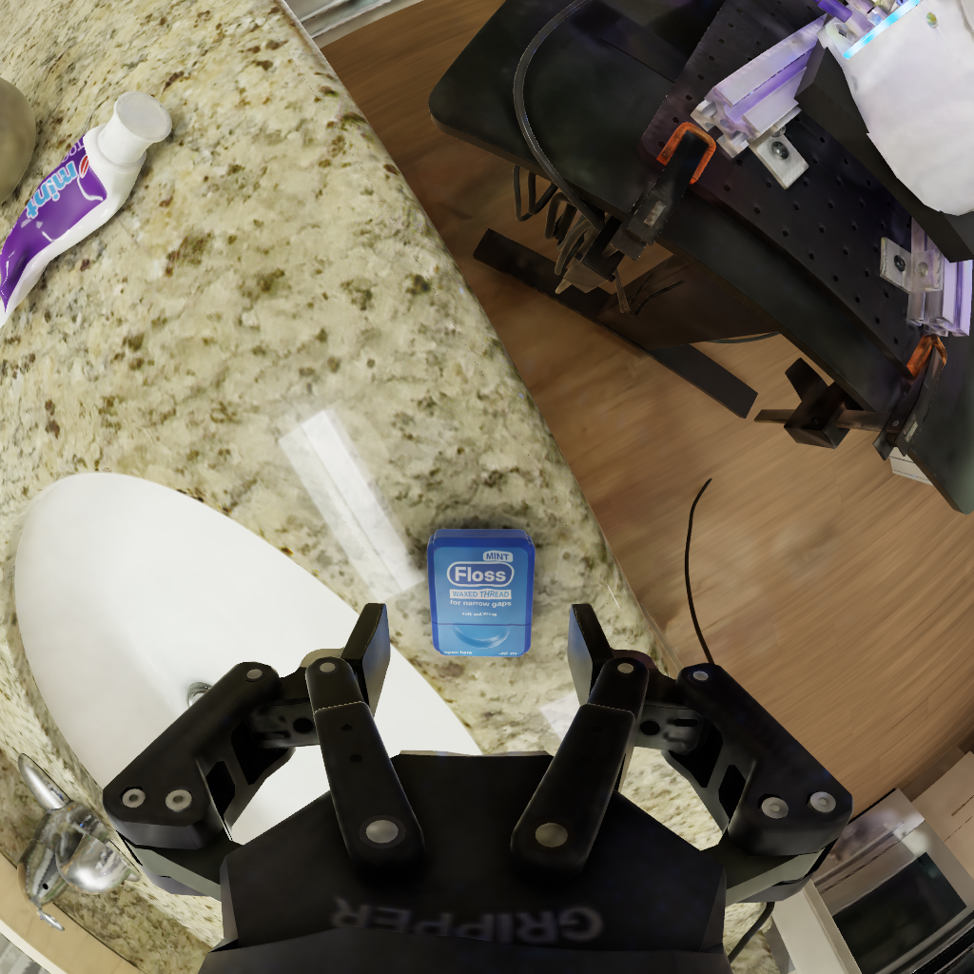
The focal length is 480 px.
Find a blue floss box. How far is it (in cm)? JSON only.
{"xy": [470, 578], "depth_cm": 17.5}
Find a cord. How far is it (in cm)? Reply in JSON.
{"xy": [527, 55], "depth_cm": 21.4}
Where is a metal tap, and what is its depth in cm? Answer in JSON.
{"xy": [102, 863], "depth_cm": 17.7}
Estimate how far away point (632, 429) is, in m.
1.007
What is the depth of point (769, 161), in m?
0.236
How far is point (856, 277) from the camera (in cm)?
25.6
